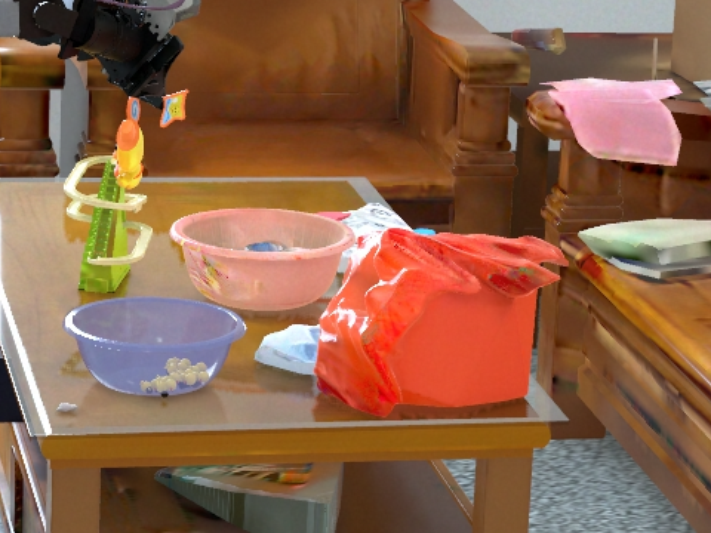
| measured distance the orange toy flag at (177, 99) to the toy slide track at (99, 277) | 0.30 m. |
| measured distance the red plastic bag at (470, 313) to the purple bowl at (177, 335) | 0.41 m. |
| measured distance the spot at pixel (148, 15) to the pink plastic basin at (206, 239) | 0.47 m. |
